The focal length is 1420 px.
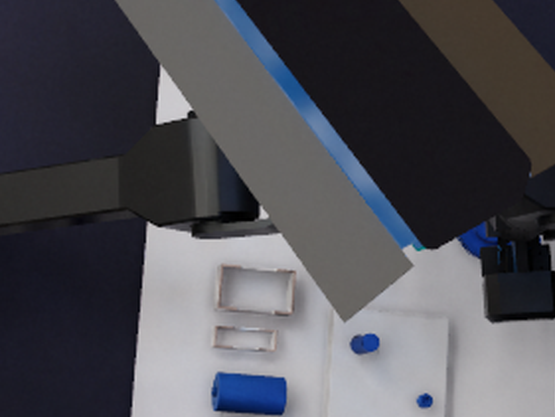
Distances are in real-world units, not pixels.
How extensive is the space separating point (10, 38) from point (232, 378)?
0.35 m

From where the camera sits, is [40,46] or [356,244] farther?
[40,46]

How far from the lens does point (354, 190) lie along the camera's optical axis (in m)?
0.57

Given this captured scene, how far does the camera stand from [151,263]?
4.003 feet

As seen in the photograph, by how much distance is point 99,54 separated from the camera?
4.088 feet

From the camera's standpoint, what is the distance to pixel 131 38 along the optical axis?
1255 millimetres

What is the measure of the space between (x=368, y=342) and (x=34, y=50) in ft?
1.25

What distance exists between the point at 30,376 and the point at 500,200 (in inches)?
28.19

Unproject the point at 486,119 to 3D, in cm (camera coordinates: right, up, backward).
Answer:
(8.2, 3.5, -55.1)

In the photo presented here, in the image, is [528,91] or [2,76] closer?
[528,91]

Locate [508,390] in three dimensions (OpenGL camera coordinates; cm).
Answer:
(20.8, -16.4, -127.5)

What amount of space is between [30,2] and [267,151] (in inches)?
27.60

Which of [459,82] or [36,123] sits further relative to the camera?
[36,123]

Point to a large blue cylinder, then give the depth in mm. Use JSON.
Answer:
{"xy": [245, 388], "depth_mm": 1188}

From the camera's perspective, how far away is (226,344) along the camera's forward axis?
4.003ft

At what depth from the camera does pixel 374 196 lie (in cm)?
56.4

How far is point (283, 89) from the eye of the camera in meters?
0.59

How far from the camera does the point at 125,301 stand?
1217mm
